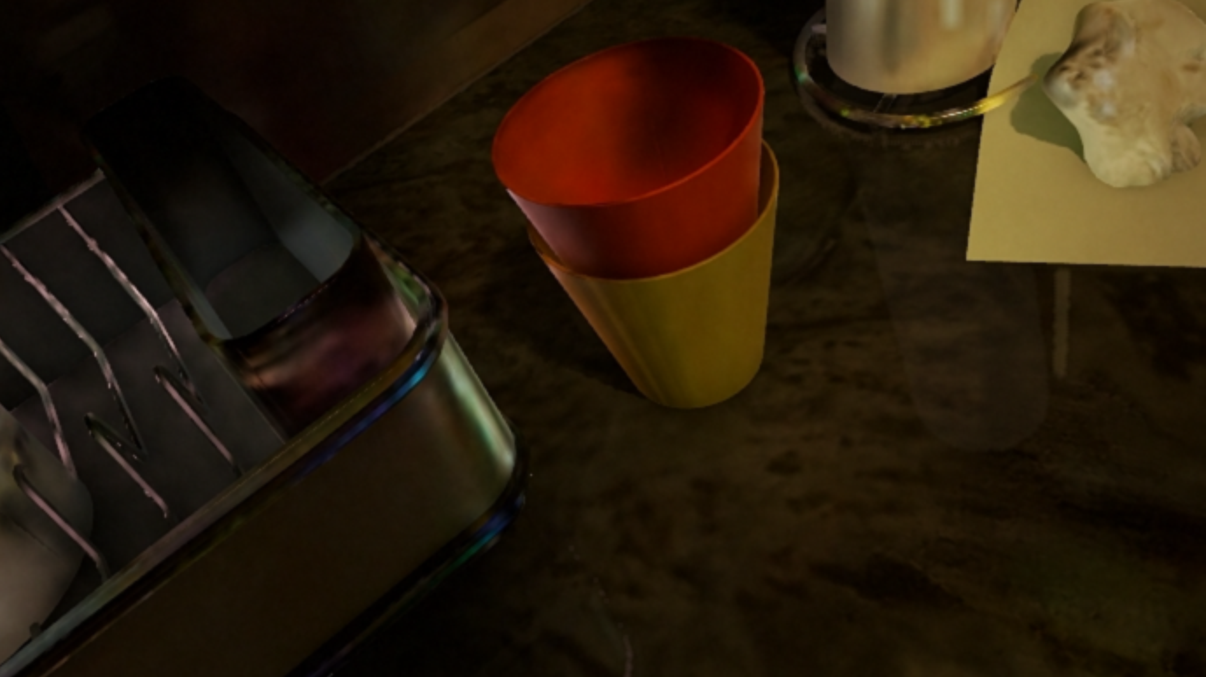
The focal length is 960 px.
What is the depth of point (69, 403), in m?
0.422
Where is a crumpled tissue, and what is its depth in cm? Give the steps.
Location: (1129, 140)
Edges: (1123, 0), (1123, 187)
Size in pixels = 187 - 0 = 187 px
Real size: about 7.1 cm
Distance from the camera = focal length * real size / size in pixels = 960 * 7.1 / 187 = 36.4 cm
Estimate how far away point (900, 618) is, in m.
0.289
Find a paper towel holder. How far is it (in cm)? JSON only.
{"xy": [811, 88], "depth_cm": 46.0}
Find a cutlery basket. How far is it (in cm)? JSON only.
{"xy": [179, 139], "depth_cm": 41.2}
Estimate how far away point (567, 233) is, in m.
0.295
